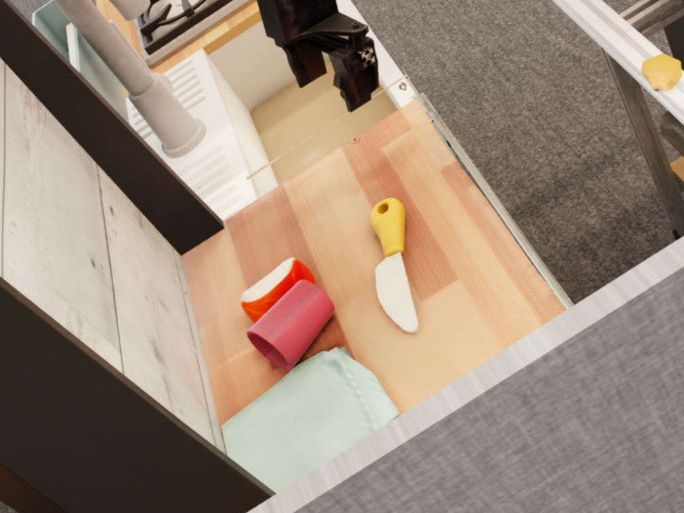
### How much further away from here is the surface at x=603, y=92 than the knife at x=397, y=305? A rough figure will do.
around 86 centimeters

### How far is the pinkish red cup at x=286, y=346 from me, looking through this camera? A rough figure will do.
around 68 centimeters

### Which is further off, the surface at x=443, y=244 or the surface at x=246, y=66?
the surface at x=246, y=66

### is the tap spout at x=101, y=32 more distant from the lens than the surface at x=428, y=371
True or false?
true

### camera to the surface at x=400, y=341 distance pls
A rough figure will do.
around 67 centimeters

